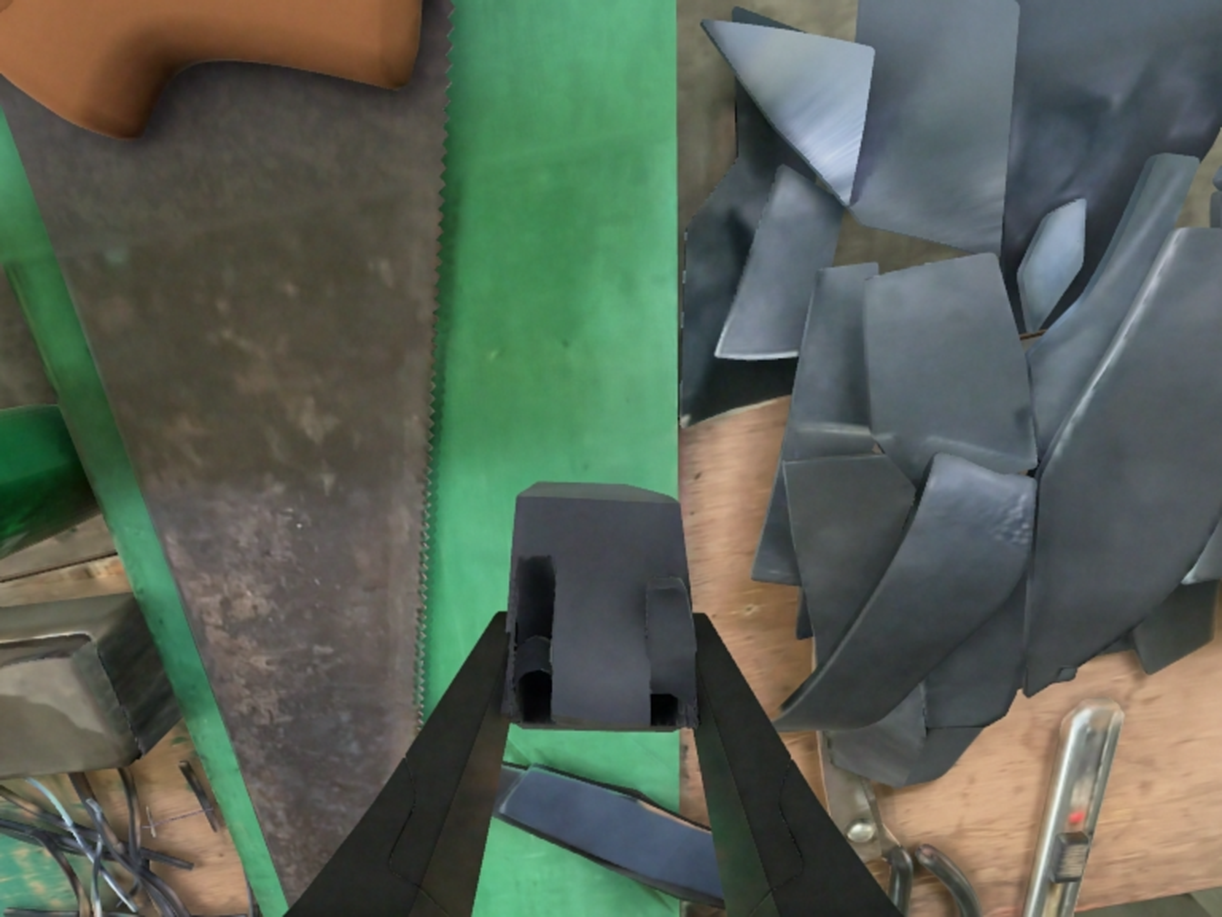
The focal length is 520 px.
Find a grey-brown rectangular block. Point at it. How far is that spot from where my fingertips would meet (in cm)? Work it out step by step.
Where the fingertips would meet: at (596, 624), depth ~ 11.9 cm
Grey-brown rectangular block: at (140, 680), depth ~ 21.5 cm
Forward = object depth - fingertip depth = 21.5 - 11.9 = 9.6 cm
Right of the fingertips ~ -19.2 cm
Down from the fingertips ~ 5.4 cm
Distance = sqrt(forward**2 + right**2 + down**2) = sqrt(9.6**2 + (-19.2)**2 + 5.4**2) = 22.1 cm
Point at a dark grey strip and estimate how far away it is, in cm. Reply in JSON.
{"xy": [947, 586], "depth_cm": 15.9}
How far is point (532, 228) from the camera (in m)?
0.17
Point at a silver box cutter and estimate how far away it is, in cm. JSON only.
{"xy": [1076, 780], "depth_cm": 25.5}
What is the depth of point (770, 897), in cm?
7.1
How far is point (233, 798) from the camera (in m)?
0.25
